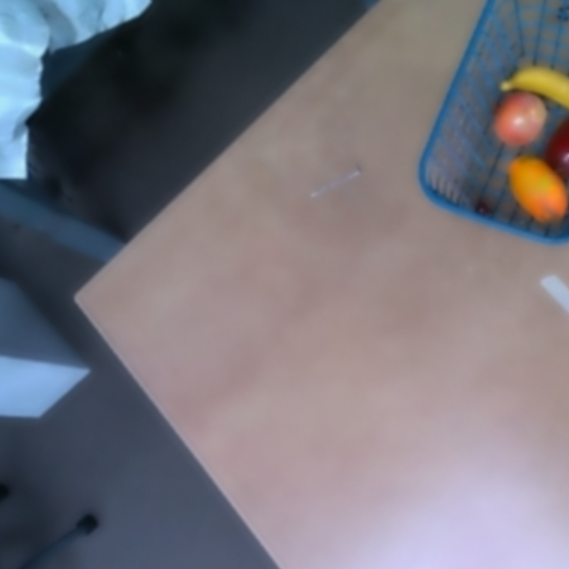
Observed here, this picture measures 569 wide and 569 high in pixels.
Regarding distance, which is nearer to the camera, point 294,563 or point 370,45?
point 294,563

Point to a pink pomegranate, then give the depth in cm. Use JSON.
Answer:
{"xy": [517, 120], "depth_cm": 100.8}

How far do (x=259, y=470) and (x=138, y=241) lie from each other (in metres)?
0.453

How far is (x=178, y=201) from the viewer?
1.247 metres

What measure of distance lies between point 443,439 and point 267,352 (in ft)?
1.032

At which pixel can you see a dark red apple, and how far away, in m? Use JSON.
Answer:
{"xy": [560, 153], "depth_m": 0.985}

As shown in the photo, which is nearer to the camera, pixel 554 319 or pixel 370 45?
pixel 554 319

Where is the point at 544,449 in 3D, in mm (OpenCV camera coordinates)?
(374, 238, 968)

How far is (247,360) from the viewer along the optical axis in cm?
114.4

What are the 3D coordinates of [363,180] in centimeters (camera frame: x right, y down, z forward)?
(12.8, -16.7, 114.7)

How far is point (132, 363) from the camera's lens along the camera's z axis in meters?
1.210

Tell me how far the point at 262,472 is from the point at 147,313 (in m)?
0.339

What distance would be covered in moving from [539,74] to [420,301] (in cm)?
38.1

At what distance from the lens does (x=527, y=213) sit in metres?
1.050

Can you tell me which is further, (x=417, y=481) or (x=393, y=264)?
(x=393, y=264)

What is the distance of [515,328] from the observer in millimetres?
1018

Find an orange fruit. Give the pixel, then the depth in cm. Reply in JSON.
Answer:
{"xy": [530, 177], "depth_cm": 100.3}

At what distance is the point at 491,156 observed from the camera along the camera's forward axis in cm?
108.7

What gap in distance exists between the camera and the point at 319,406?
3.573ft

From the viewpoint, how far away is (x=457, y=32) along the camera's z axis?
1150mm
